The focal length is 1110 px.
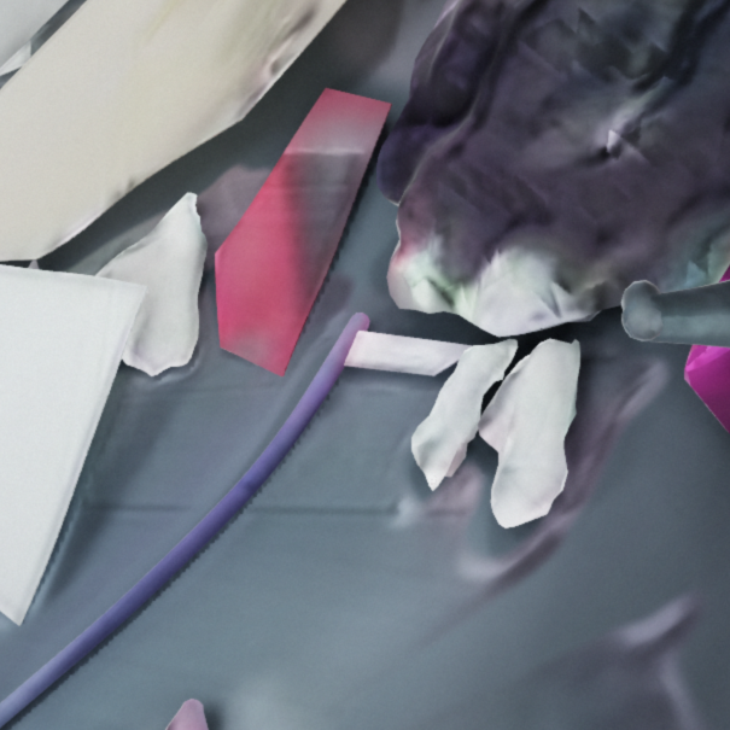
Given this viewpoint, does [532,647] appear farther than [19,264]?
No

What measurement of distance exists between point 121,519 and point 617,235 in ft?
0.56

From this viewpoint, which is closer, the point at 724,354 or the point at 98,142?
the point at 724,354

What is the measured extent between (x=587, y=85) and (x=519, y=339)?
6.3cm

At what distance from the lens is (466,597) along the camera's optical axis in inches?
9.92

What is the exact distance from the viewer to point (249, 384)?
329mm

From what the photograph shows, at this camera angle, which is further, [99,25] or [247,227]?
[99,25]

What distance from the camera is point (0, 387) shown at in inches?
15.09

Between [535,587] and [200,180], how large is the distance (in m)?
0.21

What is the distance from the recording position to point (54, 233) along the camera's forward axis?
0.41 m

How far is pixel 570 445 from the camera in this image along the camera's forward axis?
25.5cm

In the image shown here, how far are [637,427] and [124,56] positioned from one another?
0.906 ft

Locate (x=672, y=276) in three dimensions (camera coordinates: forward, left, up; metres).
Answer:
(0.241, -0.067, 0.019)

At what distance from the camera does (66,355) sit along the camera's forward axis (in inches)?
14.47

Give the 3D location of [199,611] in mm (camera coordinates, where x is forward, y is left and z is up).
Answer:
(298, 45, -66)

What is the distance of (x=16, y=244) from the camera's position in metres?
0.43

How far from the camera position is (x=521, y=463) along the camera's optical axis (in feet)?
0.80
